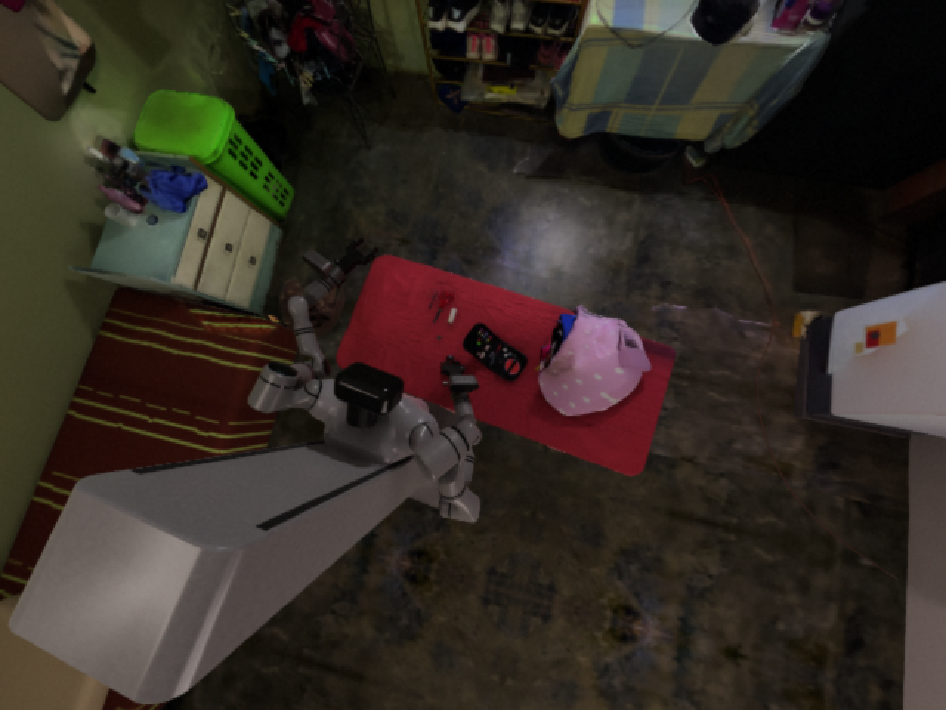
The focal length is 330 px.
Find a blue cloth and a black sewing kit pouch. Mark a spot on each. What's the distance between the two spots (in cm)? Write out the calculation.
Blue cloth: at (161, 184), depth ≈ 159.4 cm
Black sewing kit pouch: at (484, 339), depth ≈ 123.1 cm
Offset across the image ≈ 171.5 cm
Depth offset = 159.4 − 123.1 = 36.3 cm
Straight-line distance = √(offset across the image² + depth offset²) = √(171.5² + 36.3²) = 175.3 cm
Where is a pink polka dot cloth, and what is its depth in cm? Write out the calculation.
Pixel: (591, 374)
Edge pixels: (572, 415), (622, 320)
Span in the image = √((622 − 572)² + (415 − 320)²) = 107 px
True span ≈ 37.8 cm
Depth = focal length × true span ÷ span in the image = 330 × 37.8 ÷ 107 = 116.6 cm
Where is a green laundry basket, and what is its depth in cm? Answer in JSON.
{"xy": [260, 181], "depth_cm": 199.9}
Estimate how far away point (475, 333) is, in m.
1.208
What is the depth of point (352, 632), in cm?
185.3
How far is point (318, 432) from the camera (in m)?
2.040
